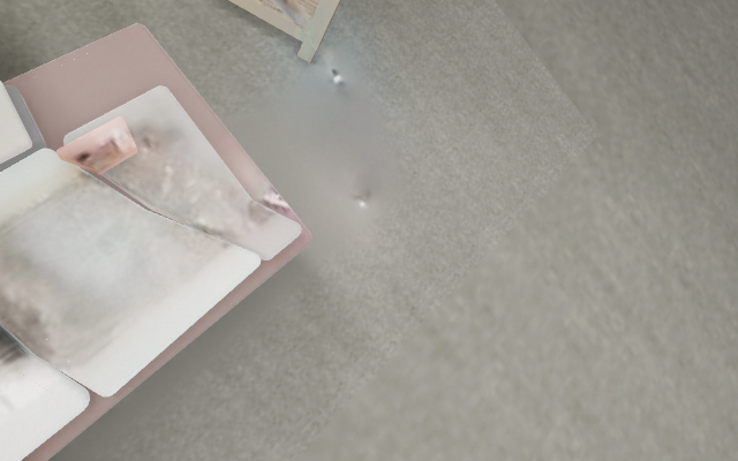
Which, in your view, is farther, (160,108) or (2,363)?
(160,108)

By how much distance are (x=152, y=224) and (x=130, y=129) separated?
96mm

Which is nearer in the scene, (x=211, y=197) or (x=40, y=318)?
(x=40, y=318)

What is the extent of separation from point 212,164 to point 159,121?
2.55 inches

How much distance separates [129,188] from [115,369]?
0.539ft

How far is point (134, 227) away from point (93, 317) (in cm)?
8.6

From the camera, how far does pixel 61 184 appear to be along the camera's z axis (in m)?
0.43

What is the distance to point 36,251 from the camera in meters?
0.41

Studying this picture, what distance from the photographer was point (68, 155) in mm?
420

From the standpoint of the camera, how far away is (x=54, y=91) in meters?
0.46

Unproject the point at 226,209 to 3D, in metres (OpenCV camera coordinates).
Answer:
(-0.143, -0.021, 0.476)

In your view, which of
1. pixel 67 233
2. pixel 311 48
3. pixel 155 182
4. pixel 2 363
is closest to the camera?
pixel 2 363

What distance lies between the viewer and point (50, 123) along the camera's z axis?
1.497 ft

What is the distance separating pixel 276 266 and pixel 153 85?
0.754ft

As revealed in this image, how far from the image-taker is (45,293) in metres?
0.40

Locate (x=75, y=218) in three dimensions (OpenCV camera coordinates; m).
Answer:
(-0.262, -0.011, 0.424)

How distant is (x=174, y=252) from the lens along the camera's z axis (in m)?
0.45

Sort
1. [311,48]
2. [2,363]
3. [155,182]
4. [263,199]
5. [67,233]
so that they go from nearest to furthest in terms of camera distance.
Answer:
[2,363]
[67,233]
[155,182]
[263,199]
[311,48]

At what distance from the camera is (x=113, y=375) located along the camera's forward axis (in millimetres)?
408

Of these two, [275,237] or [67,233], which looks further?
[275,237]

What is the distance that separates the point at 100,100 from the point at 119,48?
6.2cm

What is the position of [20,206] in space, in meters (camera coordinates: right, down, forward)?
(-0.301, -0.020, 0.410)

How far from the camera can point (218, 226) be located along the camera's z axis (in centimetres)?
46.9
